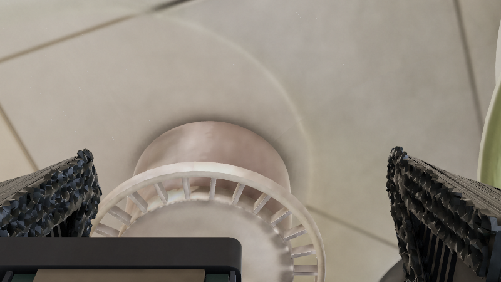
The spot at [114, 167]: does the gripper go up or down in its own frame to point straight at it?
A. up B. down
B.
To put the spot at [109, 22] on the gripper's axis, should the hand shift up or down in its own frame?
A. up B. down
B.
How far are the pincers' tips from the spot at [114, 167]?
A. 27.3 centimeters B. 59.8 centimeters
A.
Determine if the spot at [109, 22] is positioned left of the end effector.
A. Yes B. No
A.
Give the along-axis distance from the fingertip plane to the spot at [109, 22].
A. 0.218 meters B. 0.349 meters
A.
